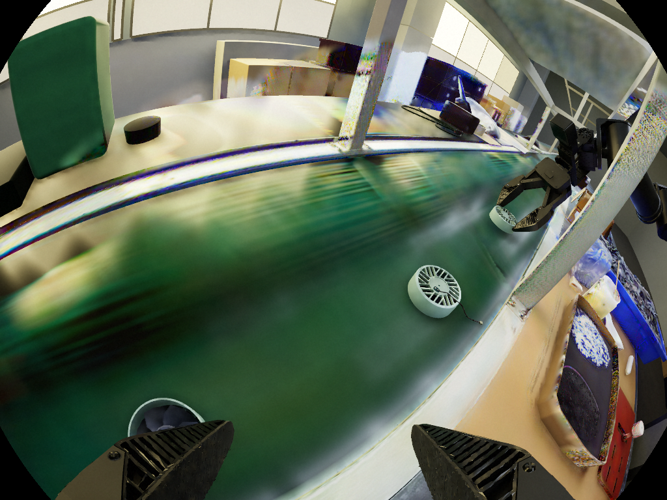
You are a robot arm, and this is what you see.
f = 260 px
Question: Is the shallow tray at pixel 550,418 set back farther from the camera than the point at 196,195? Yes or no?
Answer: No

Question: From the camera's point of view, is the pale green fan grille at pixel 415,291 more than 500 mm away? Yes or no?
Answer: No

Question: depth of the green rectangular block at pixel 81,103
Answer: About 235 mm

